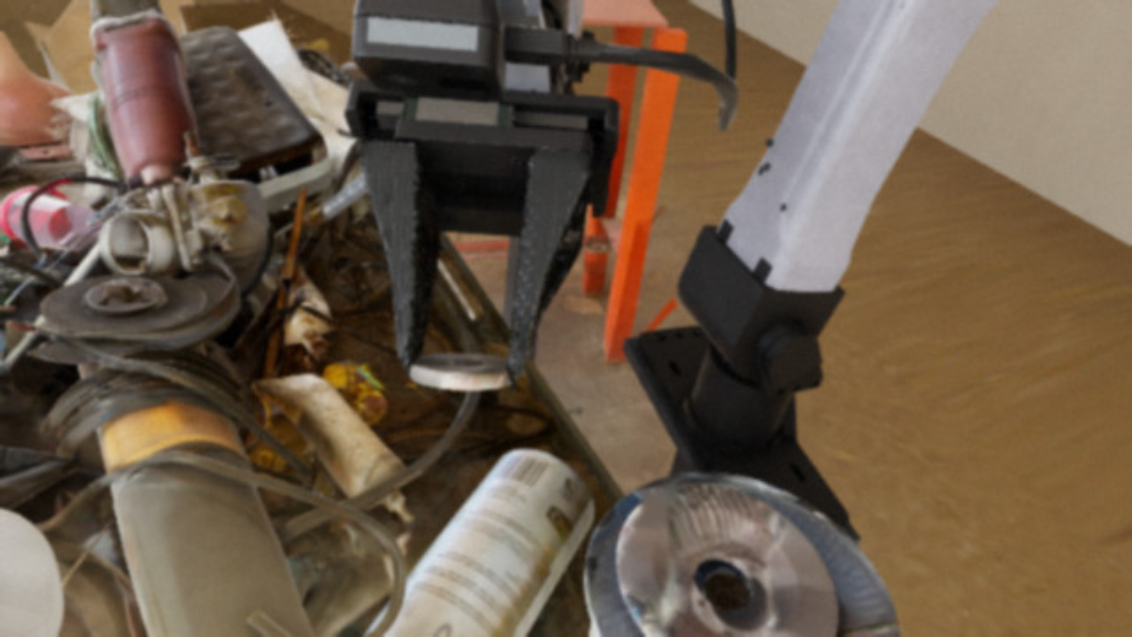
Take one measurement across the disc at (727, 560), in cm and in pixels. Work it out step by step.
Actual span ≈ 7.8 cm
Endpoints: (617, 560), (822, 560)
Span in the image = 822 - 617 = 205 px
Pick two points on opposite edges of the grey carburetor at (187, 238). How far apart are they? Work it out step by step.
Actual span ≈ 9.1 cm
Endpoints: (147, 274), (252, 183)
Span in the image = √((252 - 147)² + (274 - 183)²) = 139 px
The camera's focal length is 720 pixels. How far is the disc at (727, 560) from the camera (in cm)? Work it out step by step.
Depth = focal length × actual span / span in the image = 720 × 7.8 / 205 = 27.4 cm
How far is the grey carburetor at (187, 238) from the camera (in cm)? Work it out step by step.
Depth = focal length × actual span / span in the image = 720 × 9.1 / 139 = 47.1 cm
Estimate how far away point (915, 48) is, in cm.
32.9
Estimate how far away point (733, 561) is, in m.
0.276
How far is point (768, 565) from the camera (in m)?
0.274
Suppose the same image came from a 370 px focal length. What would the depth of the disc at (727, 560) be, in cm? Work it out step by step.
Depth = focal length × actual span / span in the image = 370 × 7.8 / 205 = 14.1 cm
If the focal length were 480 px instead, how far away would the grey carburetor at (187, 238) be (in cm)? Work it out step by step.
Depth = focal length × actual span / span in the image = 480 × 9.1 / 139 = 31.4 cm
